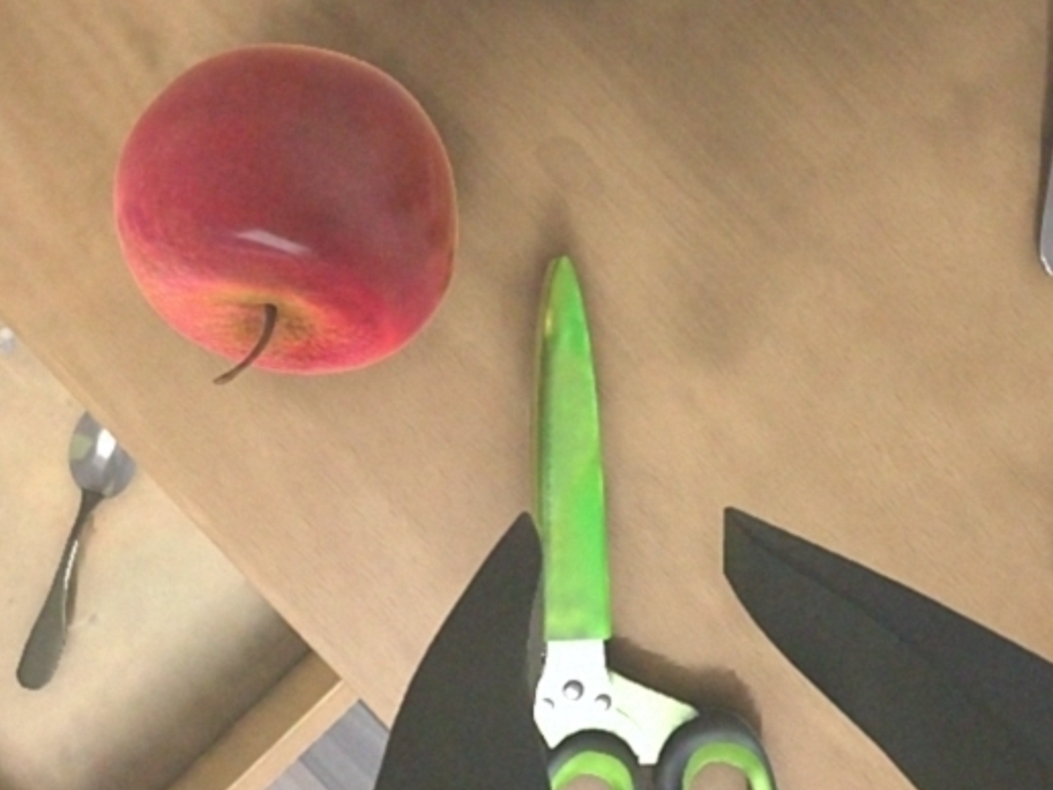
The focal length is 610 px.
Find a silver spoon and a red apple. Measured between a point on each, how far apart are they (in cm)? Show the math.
Silver spoon: at (102, 471), depth ≈ 38.6 cm
Red apple: at (300, 200), depth ≈ 11.4 cm
Offset across the image ≈ 24.4 cm
Depth offset = 38.6 - 11.4 = 27.2 cm
Total distance = √(offset across the image² + depth offset²) = √(24.4² + 27.2²) = 36.5 cm
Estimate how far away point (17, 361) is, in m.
0.389
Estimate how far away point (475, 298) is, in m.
0.195
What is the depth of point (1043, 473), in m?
0.196
